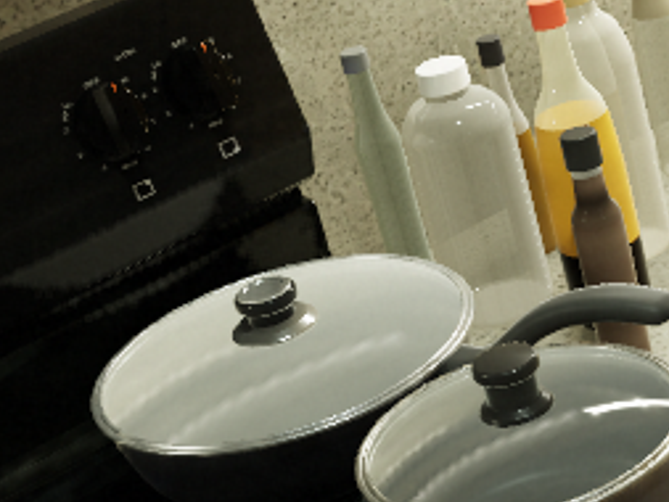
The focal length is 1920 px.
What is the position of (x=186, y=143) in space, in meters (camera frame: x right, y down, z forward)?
(-0.106, -0.076, 1.387)

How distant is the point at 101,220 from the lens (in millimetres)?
1356

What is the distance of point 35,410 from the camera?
138.1 centimetres

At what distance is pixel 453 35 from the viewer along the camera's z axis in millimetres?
1665

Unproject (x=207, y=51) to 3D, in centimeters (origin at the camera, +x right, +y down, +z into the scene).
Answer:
(-8.8, -14.0, 135.9)

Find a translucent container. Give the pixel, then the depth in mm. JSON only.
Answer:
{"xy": [461, 207], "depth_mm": 1480}

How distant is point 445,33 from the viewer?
1.660 metres

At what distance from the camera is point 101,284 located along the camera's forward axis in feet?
4.556

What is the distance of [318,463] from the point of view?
3.900ft

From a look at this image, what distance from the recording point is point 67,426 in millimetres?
1397

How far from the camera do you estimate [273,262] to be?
57.64 inches
